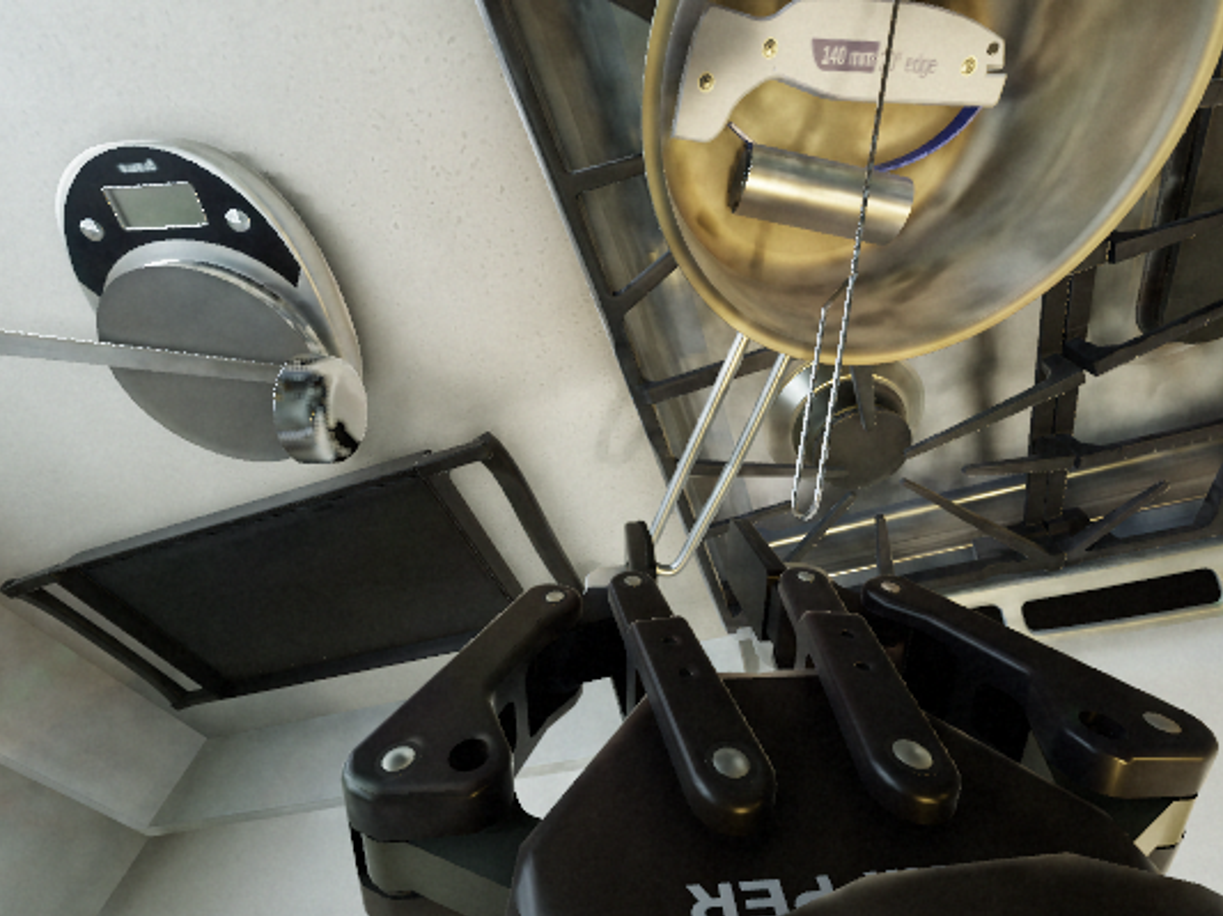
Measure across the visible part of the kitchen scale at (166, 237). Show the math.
True size ≈ 12.2 cm
Opposite edges: (199, 354), (228, 154)
Size in pixels = √((228 - 199)² + (354 - 154)²) = 202 px
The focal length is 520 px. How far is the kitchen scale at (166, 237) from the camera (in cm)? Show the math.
Depth = focal length · true size / size in pixels = 520 · 12.2 / 202 = 31.4 cm
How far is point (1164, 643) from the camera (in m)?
0.427
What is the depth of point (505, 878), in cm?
6.7
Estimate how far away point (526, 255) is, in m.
0.334
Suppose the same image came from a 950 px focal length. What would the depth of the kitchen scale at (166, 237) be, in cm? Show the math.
Depth = focal length · true size / size in pixels = 950 · 12.2 / 202 = 57.4 cm
